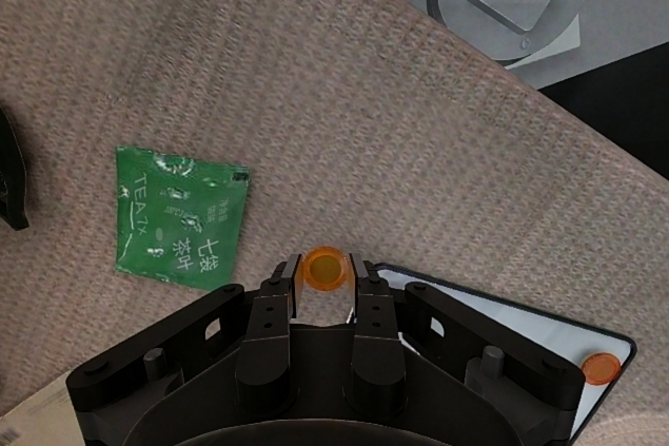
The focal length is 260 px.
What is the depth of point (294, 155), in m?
0.182
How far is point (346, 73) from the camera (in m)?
0.169
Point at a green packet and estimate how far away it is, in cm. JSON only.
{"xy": [164, 244], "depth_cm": 19.1}
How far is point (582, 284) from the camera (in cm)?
20.1
